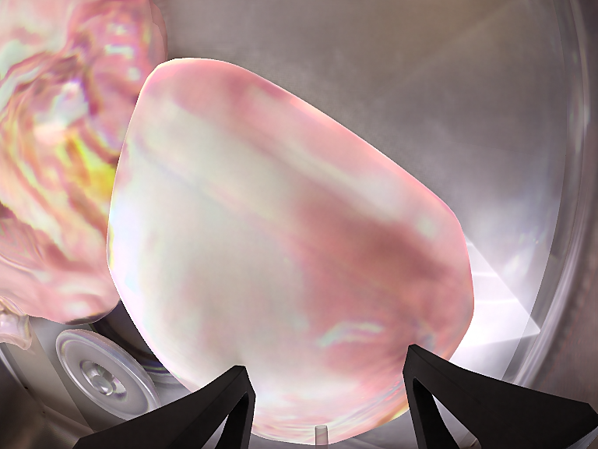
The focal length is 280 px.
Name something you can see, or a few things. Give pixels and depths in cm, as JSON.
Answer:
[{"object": "drain stopper", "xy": [121, 396], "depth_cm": 13.9}]

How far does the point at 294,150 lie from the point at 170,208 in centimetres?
4.4

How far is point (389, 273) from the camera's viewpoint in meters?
0.083

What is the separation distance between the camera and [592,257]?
0.085 meters

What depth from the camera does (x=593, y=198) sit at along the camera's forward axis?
8.2 centimetres

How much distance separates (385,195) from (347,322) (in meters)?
0.041

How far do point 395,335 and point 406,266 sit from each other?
26mm

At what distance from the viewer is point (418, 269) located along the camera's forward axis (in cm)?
8.4

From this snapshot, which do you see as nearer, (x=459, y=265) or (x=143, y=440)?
(x=143, y=440)

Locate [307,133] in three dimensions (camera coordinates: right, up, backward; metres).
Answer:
(0.002, 0.026, -0.077)

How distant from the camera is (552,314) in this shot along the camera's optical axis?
10.5 cm

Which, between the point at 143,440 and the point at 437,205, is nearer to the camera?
the point at 143,440

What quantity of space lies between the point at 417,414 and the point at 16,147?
18.5cm

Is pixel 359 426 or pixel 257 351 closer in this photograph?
pixel 257 351

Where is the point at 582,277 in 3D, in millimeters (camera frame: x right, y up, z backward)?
(150, -28, -90)

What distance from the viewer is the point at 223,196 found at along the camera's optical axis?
0.080m

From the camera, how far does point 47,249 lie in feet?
0.300

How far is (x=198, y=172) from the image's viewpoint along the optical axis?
0.081m
